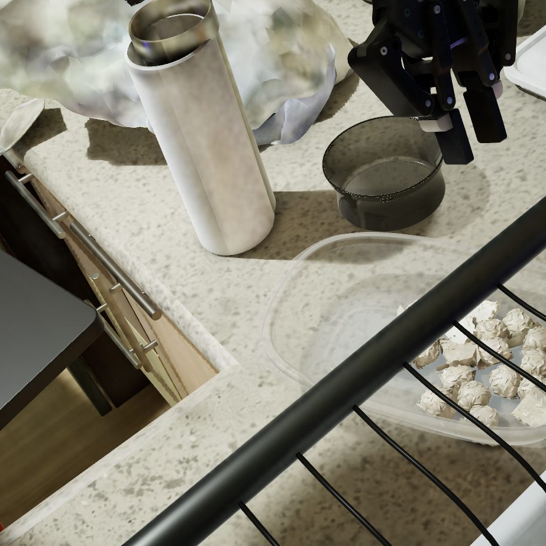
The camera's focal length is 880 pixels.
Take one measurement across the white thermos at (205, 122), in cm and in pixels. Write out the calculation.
Physical size: about 7.9 cm
Edges: (156, 138), (245, 110)
Apparent size = sqrt((245 - 156)^2 + (138 - 110)^2) = 93 px
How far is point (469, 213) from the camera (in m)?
0.76
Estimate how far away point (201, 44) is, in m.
0.67
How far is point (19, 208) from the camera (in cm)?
144.1
